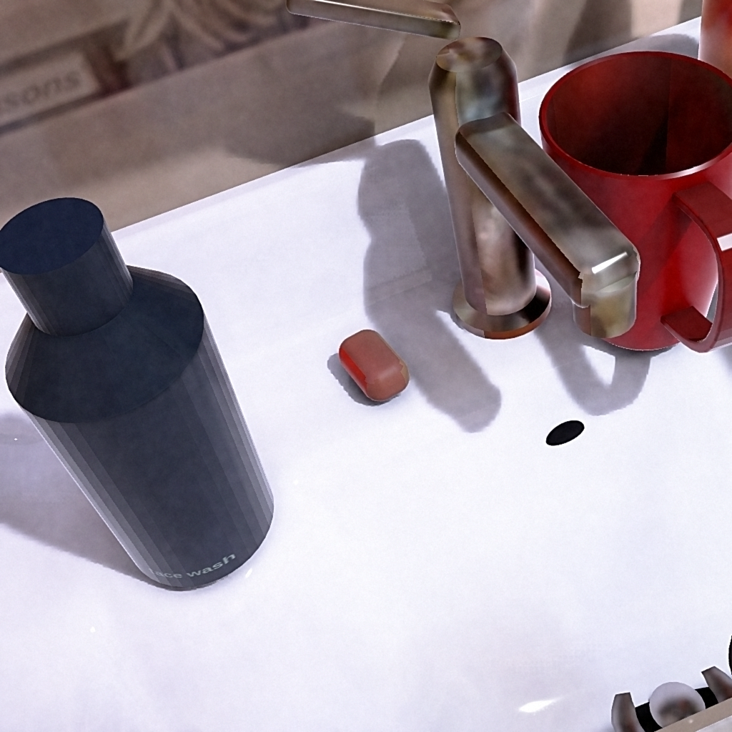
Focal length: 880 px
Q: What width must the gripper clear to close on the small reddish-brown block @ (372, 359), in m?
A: Around 0.022 metres across.
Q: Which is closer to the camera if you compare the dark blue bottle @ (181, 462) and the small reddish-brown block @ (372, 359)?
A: The dark blue bottle is nearer the lens.
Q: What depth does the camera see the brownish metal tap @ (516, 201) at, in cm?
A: 29.9 centimetres, roughly.
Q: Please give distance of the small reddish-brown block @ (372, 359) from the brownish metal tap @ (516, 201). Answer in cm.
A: Just about 10.9 centimetres.
